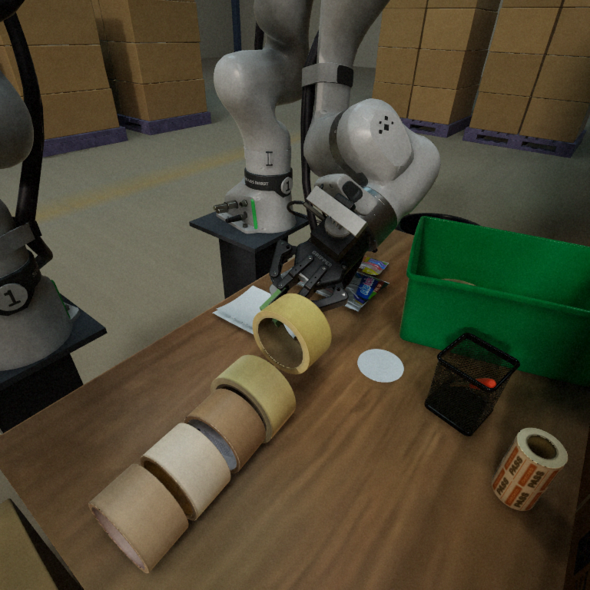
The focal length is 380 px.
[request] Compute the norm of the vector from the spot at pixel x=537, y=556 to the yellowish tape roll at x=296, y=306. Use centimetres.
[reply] 36.6 centimetres
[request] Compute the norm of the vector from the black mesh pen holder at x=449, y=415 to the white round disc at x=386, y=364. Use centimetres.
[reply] 12.6 centimetres
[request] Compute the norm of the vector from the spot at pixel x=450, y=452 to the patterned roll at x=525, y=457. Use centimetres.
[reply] 10.8 centimetres
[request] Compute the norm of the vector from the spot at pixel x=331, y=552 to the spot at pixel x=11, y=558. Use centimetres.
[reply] 55.4 centimetres
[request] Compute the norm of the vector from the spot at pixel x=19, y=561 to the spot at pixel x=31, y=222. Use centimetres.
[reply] 53.1 centimetres
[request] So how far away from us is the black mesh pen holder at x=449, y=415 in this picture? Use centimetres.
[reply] 51.3 centimetres
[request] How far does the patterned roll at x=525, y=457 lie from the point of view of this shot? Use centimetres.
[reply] 39.2 centimetres
